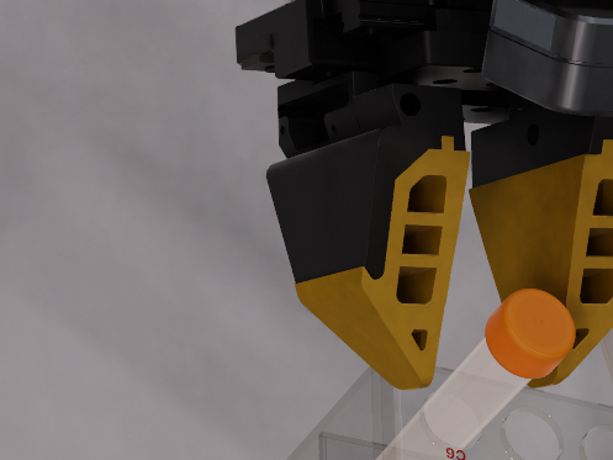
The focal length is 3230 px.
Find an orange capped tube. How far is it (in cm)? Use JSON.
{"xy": [453, 408], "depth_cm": 83.5}
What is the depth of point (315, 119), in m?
0.85
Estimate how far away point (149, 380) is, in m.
0.90
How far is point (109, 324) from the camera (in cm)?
90.6
